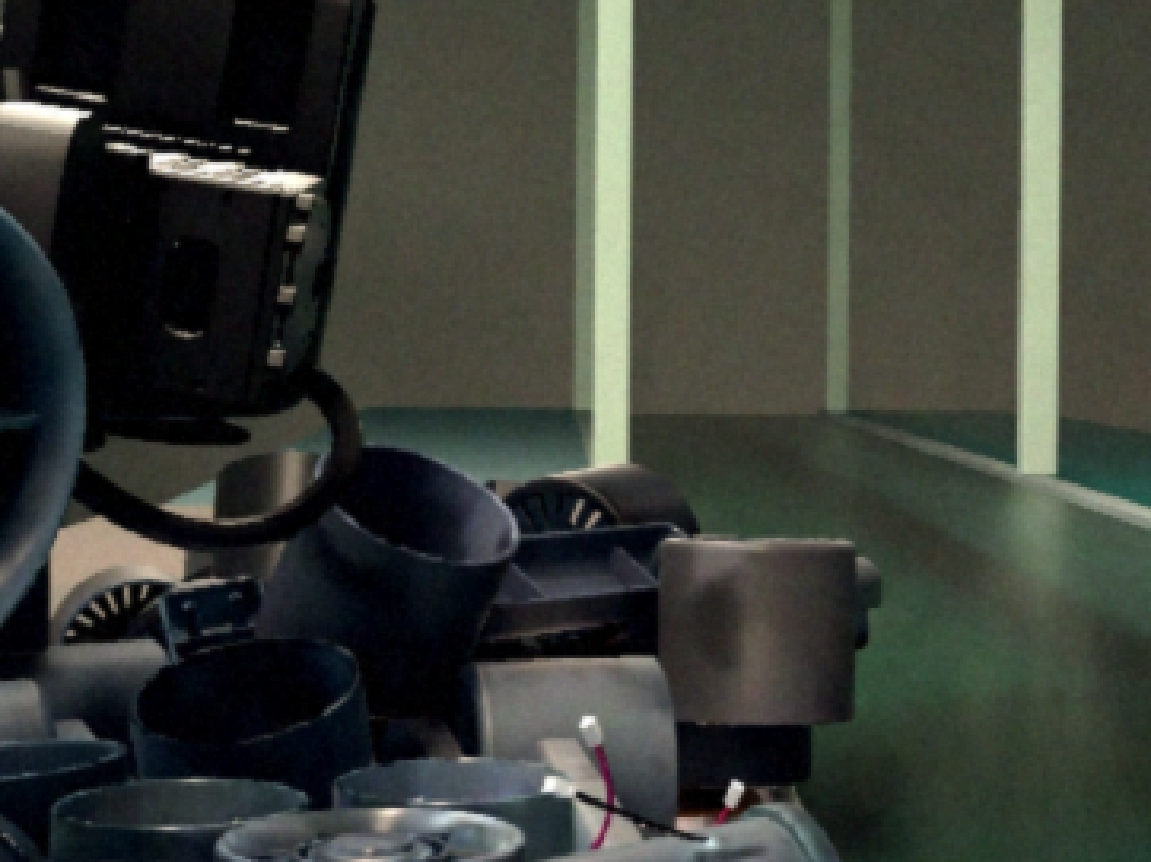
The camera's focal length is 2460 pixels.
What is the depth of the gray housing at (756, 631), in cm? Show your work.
Real span ≈ 6.0 cm
Edge pixels: (658, 631), (855, 631)
Span in the image = 855 - 658 = 197 px
Depth = focal length · real span / span in the image = 2460 · 6.0 / 197 = 74.9 cm
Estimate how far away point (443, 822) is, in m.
0.51
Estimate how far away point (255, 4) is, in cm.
56.3
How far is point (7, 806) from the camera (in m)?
0.53
